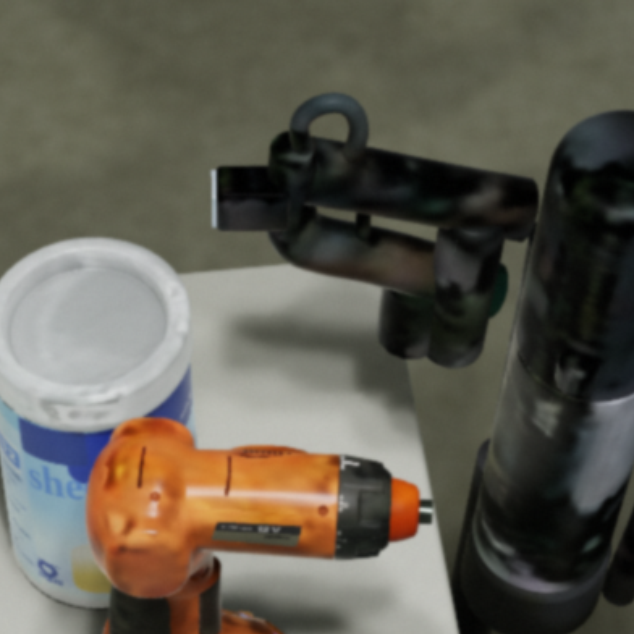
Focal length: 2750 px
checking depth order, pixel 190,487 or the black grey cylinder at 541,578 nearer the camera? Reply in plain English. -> Pixel 190,487, I think.
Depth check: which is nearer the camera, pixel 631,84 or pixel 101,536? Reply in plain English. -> That's pixel 101,536.
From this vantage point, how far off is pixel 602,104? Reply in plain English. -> I'd estimate 292 centimetres.
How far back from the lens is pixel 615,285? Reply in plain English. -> Roughly 137 centimetres from the viewpoint.
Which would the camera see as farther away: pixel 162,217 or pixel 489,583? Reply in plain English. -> Pixel 162,217 is more distant.
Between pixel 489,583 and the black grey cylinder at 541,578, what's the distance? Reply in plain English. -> ~4 centimetres
